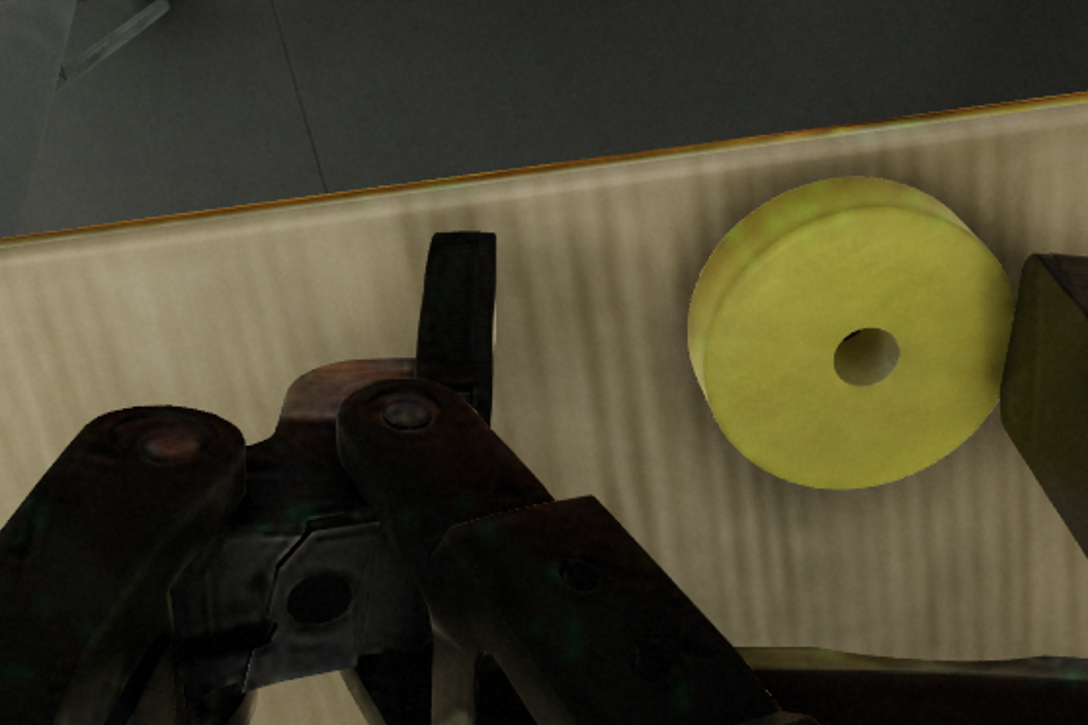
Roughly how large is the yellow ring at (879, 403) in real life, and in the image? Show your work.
True size: about 3.6 cm
Opposite edges: (709, 403), (996, 259)
Apparent size = sqrt((996 - 709)^2 + (403 - 259)^2) = 321 px
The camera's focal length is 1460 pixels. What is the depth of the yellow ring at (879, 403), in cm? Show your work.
Distance from the camera = focal length * true size / apparent size = 1460 * 3.6 / 321 = 16.4 cm
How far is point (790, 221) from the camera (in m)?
0.162
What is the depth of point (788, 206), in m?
0.165
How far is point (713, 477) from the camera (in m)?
0.187
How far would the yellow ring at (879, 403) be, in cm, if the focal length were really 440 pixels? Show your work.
Distance from the camera = focal length * true size / apparent size = 440 * 3.6 / 321 = 4.9 cm
